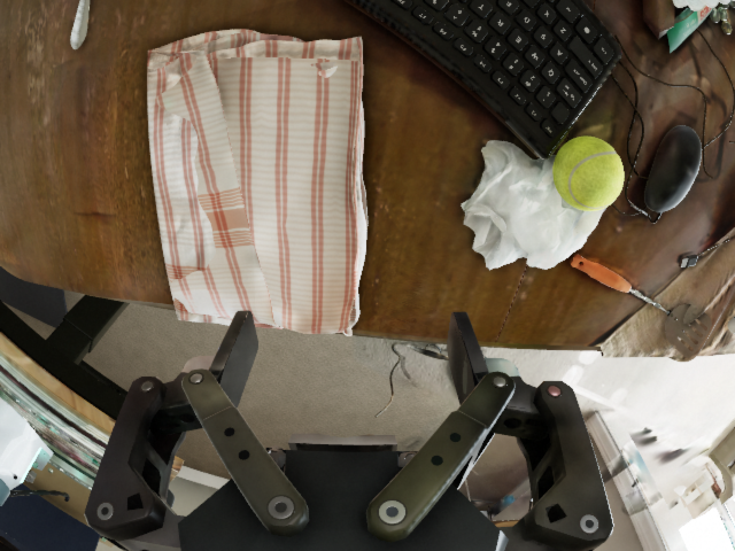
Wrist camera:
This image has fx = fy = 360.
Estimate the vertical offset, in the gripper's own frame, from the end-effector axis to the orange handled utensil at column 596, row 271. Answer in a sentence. The gripper's vertical error to the orange handled utensil at column 596, row 271, expressed in its own frame, is 2.7 in down.
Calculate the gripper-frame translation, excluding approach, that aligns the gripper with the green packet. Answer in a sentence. The end effector points straight at the green packet after shifting 12.6 in to the right and 8.4 in up.
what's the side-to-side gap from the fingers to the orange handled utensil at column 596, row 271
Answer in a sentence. Measured left/right from the fingertips, the orange handled utensil sits 10.0 in to the right.
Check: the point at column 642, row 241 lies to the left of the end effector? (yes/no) No
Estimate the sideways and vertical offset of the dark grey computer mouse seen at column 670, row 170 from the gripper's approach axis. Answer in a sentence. The sideways and vertical offset from the gripper's axis to the dark grey computer mouse seen at column 670, row 170 is 12.2 in to the right and 2.2 in up.
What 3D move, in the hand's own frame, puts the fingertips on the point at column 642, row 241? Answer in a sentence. The fingertips will meet the point at column 642, row 241 after a gripper-frame move of 12.7 in to the right, 1.4 in down and 6.6 in forward.
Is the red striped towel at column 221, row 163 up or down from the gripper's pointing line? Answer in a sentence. In the end effector's frame, the vertical direction toward the red striped towel at column 221, row 163 is up.
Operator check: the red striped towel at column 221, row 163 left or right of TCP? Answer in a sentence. With respect to the fingers, the red striped towel is located on the left.
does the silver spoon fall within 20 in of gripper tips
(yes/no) Yes
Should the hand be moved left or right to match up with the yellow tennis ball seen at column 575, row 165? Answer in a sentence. To center on the yellow tennis ball seen at column 575, row 165, the arm must translate right.
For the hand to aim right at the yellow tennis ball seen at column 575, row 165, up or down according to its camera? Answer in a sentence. In the gripper's camera frame, the direction toward the yellow tennis ball seen at column 575, row 165 is up.
